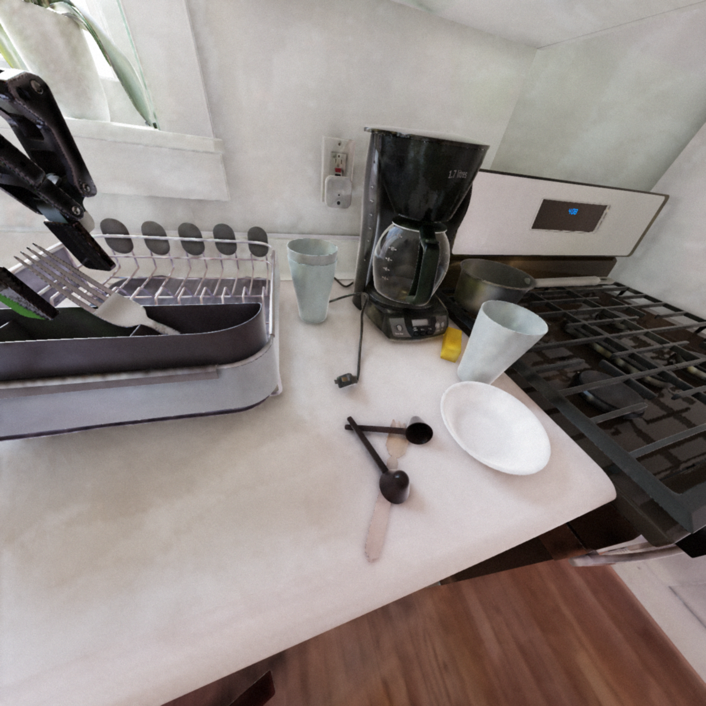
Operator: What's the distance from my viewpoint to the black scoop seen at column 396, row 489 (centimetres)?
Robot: 24.6
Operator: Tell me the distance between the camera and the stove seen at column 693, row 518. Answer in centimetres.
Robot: 25.0
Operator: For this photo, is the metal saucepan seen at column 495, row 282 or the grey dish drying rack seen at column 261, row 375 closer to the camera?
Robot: grey dish drying rack
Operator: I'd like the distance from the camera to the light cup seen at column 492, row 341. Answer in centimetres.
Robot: 32.6
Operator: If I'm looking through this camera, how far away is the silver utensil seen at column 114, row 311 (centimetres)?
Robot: 19.9
